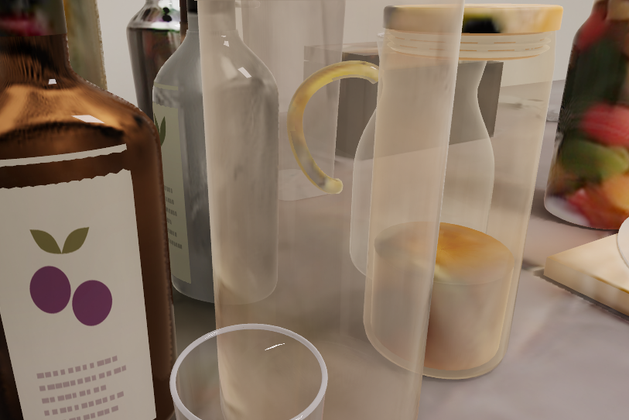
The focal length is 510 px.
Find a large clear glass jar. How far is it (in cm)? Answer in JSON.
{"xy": [290, 98], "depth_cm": 17.4}
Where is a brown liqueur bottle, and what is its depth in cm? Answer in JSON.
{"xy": [61, 175], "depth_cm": 19.6}
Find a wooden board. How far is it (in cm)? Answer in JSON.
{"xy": [617, 289], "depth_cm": 35.3}
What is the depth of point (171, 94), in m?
0.324
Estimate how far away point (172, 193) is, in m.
0.349
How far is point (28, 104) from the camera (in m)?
0.193
